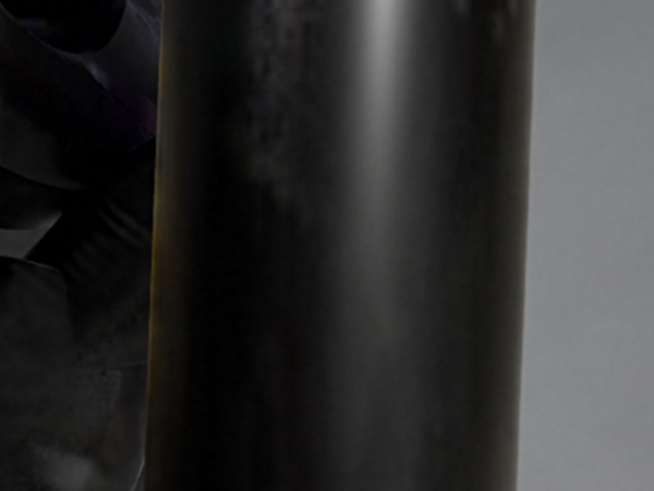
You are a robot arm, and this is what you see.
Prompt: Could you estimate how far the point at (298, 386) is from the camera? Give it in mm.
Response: 94mm

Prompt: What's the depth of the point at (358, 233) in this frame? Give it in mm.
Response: 95mm

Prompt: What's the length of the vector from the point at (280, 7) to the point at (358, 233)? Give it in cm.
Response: 1.9cm

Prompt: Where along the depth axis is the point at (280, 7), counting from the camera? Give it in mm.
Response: 97mm

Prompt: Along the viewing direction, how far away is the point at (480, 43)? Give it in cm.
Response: 9.9cm

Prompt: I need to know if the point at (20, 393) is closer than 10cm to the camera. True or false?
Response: false

